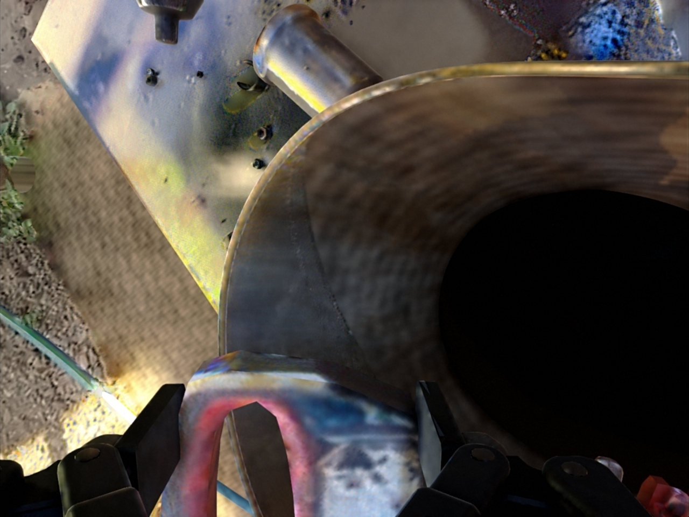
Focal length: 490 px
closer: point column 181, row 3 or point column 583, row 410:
Point column 583, row 410
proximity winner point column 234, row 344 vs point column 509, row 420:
Point column 234, row 344
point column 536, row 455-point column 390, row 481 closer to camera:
Point column 390, row 481
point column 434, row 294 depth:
452 millimeters
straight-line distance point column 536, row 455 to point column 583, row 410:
62 millimeters
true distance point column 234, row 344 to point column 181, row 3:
371 millimeters
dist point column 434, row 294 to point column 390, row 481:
310 millimeters
